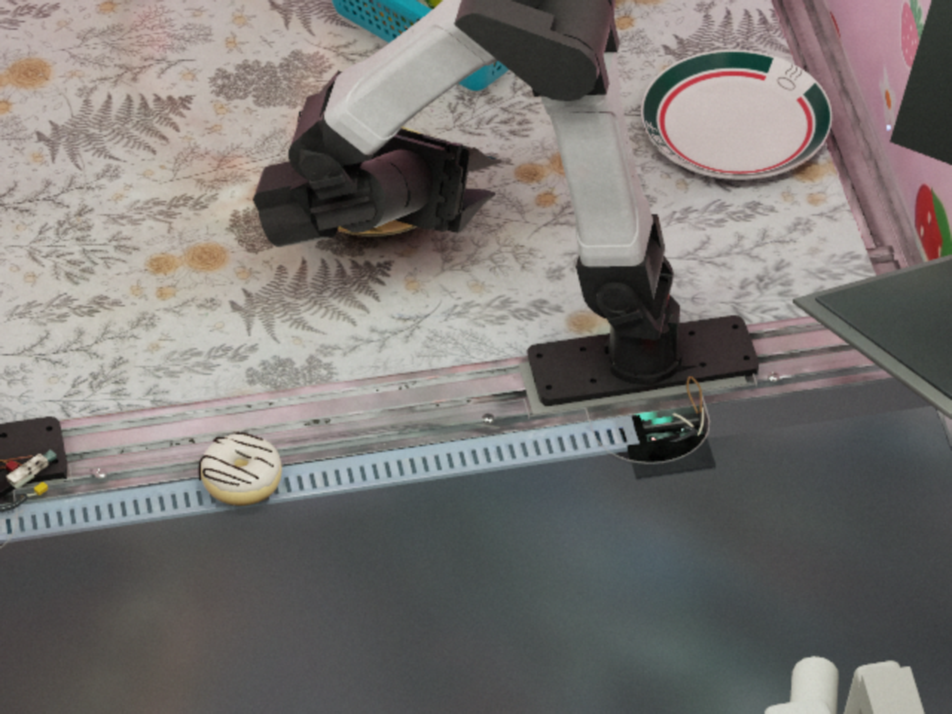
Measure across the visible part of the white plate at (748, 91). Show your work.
Actual span ≈ 18.0 cm
Edges: (641, 114), (831, 114)
Apparent span = 831 - 641 = 190 px
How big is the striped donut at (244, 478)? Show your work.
Actual span ≈ 7.2 cm
Edges: (198, 468), (281, 468)
Apparent span = 281 - 198 = 83 px
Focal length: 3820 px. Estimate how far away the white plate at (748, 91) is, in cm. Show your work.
Distance = focal length * actual span / apparent span = 3820 * 18.0 / 190 = 361.9 cm
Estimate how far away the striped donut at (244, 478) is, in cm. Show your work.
Distance = focal length * actual span / apparent span = 3820 * 7.2 / 83 = 331.4 cm
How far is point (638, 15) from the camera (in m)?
3.754
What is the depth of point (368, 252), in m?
3.521
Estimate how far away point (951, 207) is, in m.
3.452
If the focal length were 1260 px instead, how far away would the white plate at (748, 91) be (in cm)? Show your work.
Distance = focal length * actual span / apparent span = 1260 * 18.0 / 190 = 119.4 cm
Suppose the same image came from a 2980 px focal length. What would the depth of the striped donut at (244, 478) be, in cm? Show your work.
Distance = focal length * actual span / apparent span = 2980 * 7.2 / 83 = 258.5 cm
